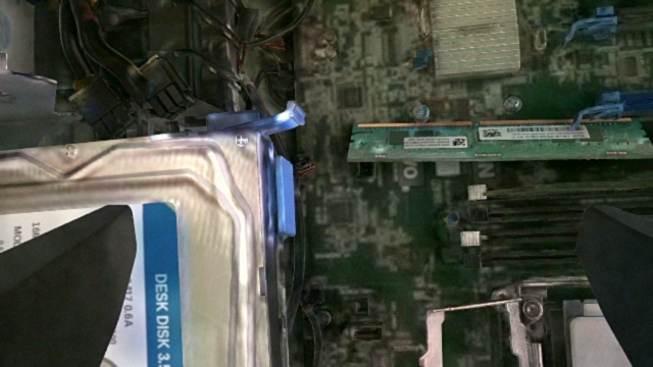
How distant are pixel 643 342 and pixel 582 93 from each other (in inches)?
8.10

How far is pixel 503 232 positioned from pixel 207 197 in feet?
0.484

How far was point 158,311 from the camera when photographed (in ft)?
0.614

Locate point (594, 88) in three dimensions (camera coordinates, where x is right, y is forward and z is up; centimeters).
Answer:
(12.7, 27.4, 4.5)

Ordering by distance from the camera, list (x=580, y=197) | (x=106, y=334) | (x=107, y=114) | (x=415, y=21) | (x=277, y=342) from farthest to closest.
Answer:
(x=415, y=21), (x=580, y=197), (x=107, y=114), (x=277, y=342), (x=106, y=334)

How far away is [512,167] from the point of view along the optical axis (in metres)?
0.277

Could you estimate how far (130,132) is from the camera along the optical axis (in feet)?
0.898

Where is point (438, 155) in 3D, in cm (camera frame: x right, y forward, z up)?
(5.1, 26.2, 1.3)

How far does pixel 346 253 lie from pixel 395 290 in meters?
0.030

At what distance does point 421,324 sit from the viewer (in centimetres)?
27.6

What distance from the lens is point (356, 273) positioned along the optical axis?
0.931 ft

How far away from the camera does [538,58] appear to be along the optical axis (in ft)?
0.917

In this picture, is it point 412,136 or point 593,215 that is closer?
point 593,215

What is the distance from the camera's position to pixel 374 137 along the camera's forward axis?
0.279m

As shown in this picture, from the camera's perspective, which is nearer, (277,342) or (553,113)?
(277,342)

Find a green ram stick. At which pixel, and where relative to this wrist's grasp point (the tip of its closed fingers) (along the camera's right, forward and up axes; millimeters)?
(430, 141), offset (42, 158, 29)

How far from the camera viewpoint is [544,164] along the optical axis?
0.274 meters

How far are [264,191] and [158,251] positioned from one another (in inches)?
1.57
